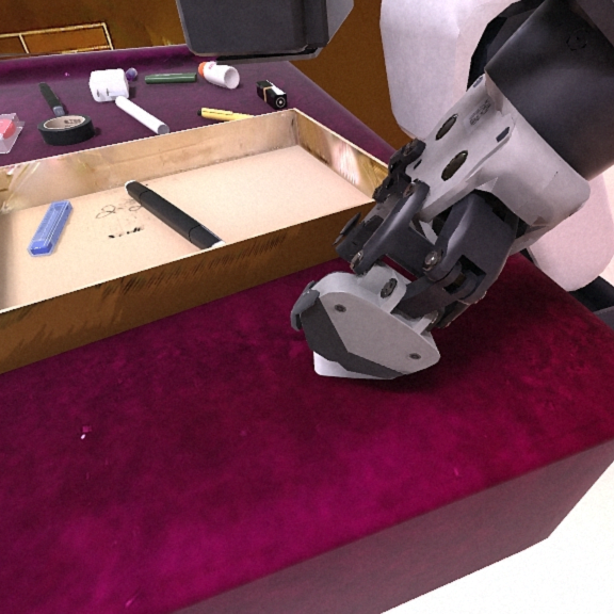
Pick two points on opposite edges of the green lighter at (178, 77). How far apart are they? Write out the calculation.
True size ~ 8.2 cm
Edges: (145, 79), (197, 77)
Apparent size = sqrt((197 - 145)**2 + (79 - 77)**2) = 52 px
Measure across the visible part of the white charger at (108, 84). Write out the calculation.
True size ~ 5.0 cm
Edges: (90, 87), (127, 83)
Apparent size = sqrt((127 - 90)**2 + (87 - 83)**2) = 37 px
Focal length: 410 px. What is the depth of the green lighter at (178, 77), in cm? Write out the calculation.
Distance from the camera = focal length * true size / apparent size = 410 * 8.2 / 52 = 64.7 cm
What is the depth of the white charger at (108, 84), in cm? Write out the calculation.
Distance from the camera = focal length * true size / apparent size = 410 * 5.0 / 37 = 55.4 cm
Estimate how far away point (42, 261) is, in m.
0.309
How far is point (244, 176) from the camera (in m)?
0.411
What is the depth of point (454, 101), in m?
0.478
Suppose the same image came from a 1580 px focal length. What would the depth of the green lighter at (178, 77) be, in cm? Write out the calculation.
Distance from the camera = focal length * true size / apparent size = 1580 * 8.2 / 52 = 249.2 cm
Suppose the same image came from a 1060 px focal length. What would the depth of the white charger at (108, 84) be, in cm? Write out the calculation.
Distance from the camera = focal length * true size / apparent size = 1060 * 5.0 / 37 = 143.2 cm
